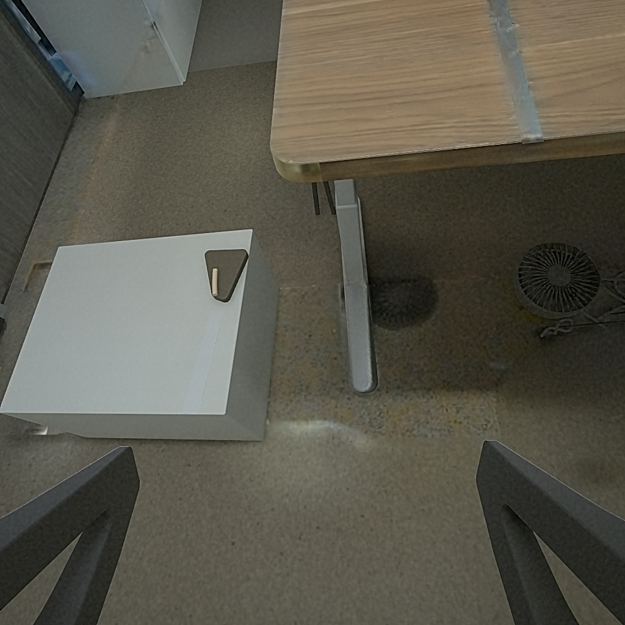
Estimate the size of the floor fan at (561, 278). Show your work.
Real size ~ 21.6 cm
Endpoints: (514, 286), (599, 272)
Size in the image = sqrt((599 - 514)**2 + (286 - 272)**2) = 86 px
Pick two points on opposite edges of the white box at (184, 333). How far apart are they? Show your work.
Real size ~ 59.6 cm
Endpoints: (28, 330), (274, 335)
Size in the image = sqrt((274 - 28)**2 + (335 - 330)**2) = 246 px
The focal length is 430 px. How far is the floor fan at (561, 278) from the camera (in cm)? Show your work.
Depth = focal length * real size / size in the image = 430 * 21.6 / 86 = 108.0 cm
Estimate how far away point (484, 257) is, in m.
1.275
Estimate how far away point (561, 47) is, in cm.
37.5
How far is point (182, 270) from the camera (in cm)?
103.1
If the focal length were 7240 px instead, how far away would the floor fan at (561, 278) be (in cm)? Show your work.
Depth = focal length * real size / size in the image = 7240 * 21.6 / 86 = 1818.4 cm
